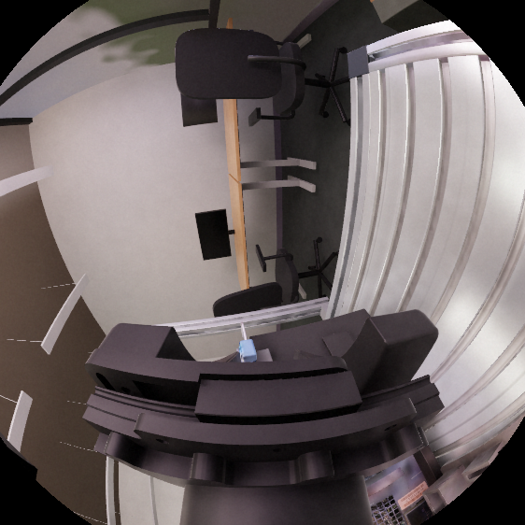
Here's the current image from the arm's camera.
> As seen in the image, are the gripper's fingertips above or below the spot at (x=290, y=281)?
below
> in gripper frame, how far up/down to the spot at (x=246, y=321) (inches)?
7.6 in down
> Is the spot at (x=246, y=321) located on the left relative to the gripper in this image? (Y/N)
Y
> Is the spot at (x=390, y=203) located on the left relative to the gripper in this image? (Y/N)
N
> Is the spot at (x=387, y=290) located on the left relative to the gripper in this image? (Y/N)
N
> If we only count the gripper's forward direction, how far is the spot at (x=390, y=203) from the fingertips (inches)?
approximately 3.6 in
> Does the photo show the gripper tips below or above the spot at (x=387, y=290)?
below
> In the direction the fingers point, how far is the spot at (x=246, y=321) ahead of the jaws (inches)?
approximately 10.1 in
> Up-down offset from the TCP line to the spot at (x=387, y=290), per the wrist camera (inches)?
0.3 in up
